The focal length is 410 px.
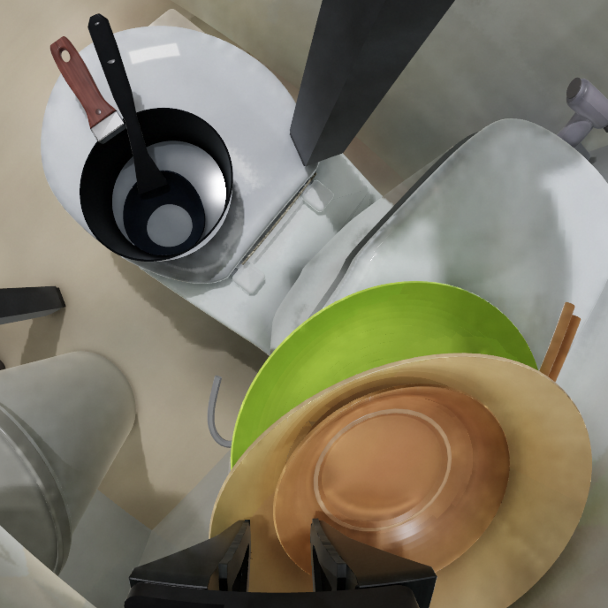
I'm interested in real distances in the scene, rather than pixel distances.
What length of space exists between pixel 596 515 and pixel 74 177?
2.163 ft

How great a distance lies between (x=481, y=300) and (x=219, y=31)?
1000mm

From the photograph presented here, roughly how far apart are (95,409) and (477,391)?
66.5 cm

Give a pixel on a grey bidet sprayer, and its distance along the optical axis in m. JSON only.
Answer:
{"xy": [591, 105], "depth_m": 0.333}

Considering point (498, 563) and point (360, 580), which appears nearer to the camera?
point (360, 580)

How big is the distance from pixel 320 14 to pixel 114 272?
2.588 ft

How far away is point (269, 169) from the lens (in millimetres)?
528

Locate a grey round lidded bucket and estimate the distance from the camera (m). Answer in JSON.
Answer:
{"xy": [84, 431], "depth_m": 0.570}

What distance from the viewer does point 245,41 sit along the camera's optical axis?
83.7cm

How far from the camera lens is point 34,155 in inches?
32.66

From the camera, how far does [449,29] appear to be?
439 millimetres

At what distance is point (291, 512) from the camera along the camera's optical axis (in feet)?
0.63

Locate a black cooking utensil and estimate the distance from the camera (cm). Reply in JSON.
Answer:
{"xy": [151, 180], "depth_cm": 46.6}

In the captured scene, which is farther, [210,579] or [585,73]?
[585,73]

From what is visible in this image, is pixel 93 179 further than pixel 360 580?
Yes

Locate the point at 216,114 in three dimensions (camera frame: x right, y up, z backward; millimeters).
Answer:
(-118, 261, -513)

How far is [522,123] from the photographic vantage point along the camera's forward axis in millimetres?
255

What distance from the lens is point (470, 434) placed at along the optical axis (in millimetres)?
203

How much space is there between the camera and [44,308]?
75.8 cm

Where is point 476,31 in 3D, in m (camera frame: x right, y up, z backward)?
(0.228, 0.343, -0.409)
